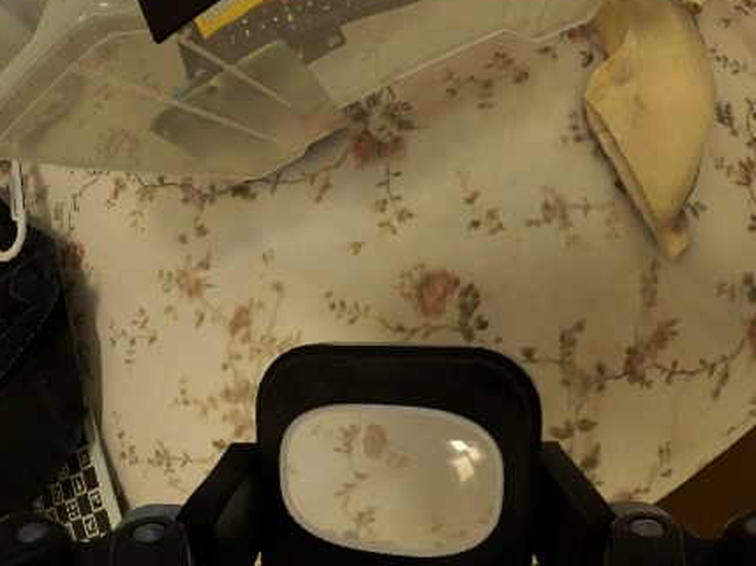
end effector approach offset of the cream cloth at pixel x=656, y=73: 6.8 in
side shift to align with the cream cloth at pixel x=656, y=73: 6.7 in right
